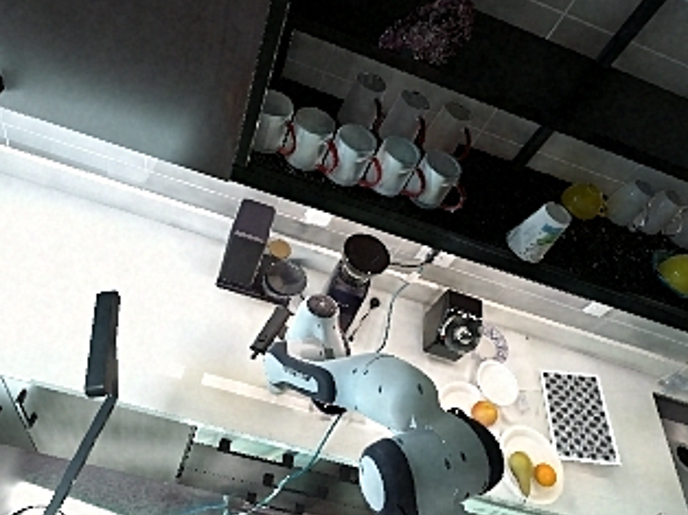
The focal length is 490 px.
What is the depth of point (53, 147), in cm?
144.2
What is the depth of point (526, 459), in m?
1.434
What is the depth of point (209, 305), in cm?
148.0
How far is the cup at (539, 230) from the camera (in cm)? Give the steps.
Physical size ≈ 13.0 cm
Endpoints: (517, 254), (562, 208)
Apparent size = √((562 - 517)² + (254 - 208)²) = 64 px
Depth = focal length × physical size / apparent size = 490 × 13.0 / 64 = 99.5 cm
